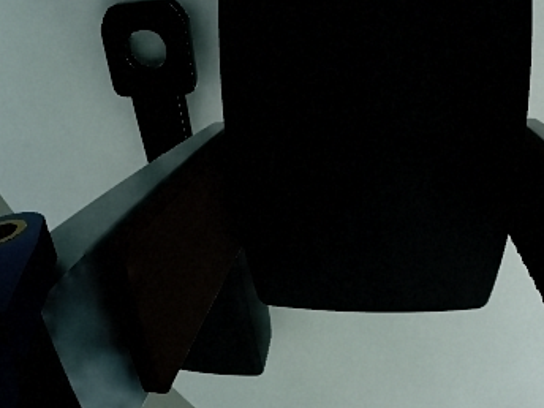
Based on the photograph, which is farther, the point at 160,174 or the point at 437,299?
the point at 437,299

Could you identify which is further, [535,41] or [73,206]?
[73,206]

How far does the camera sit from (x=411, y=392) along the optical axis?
0.267 m

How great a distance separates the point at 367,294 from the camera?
9.1cm

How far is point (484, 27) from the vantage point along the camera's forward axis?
2.35 inches

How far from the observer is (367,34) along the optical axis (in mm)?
63

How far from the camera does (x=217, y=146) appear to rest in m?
0.084

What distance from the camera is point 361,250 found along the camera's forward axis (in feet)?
0.274

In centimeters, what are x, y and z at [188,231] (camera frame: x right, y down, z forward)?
(-1.1, 0.4, 6.7)

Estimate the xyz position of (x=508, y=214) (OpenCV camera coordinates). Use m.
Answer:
(0.039, 0.002, 0.075)

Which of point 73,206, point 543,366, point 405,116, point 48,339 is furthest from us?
point 543,366

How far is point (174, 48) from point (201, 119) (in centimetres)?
3.0

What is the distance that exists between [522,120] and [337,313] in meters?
0.171

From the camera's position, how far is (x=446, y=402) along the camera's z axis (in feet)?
0.891

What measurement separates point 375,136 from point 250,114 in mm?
19

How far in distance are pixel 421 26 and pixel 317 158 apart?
2.5cm

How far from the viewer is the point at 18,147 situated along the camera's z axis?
187 mm

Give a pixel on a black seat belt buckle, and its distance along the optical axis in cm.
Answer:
(366,86), 6.7 cm
